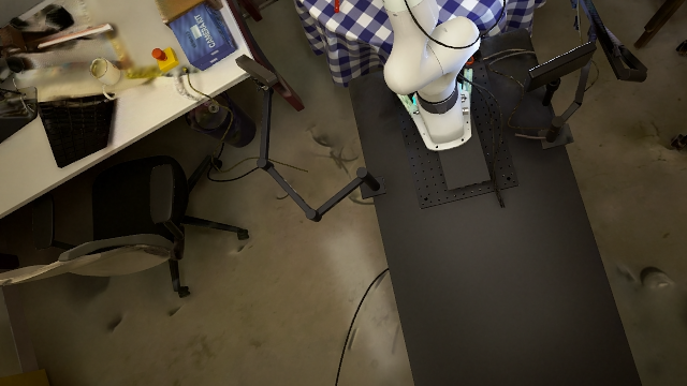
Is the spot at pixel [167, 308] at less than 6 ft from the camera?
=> no
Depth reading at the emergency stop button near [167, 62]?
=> 6.3 ft
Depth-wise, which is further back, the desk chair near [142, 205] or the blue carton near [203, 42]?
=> the desk chair
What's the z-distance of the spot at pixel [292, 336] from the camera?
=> 7.9 ft
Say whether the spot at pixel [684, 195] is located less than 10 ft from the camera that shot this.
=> yes
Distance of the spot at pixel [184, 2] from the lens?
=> 6.2 ft
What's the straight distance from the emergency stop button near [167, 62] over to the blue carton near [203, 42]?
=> 0.6 ft
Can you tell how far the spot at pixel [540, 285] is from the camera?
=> 4.8 ft
